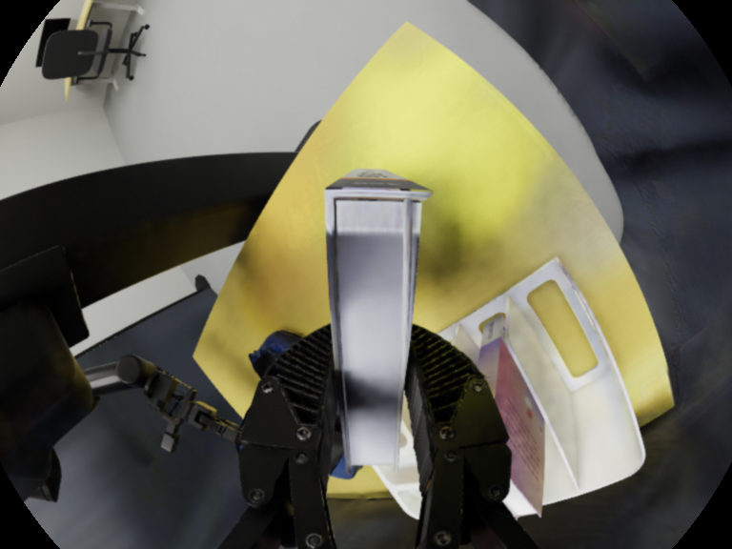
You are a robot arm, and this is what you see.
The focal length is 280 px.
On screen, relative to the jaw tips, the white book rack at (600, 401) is lower.
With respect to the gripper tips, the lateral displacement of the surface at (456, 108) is 0.111 metres to the right.
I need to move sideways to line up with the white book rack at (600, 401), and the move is 0.336 metres to the right.
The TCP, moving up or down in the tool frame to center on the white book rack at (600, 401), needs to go 0.192 metres down.
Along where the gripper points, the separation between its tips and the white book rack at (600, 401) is 0.073 metres.
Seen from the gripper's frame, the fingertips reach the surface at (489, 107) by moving 0.149 metres to the right, 0.166 metres up and 0.229 metres forward.
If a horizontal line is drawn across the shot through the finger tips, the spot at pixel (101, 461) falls below it.
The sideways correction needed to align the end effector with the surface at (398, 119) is 0.041 metres to the right.
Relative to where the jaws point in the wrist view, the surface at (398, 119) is 0.145 metres up.
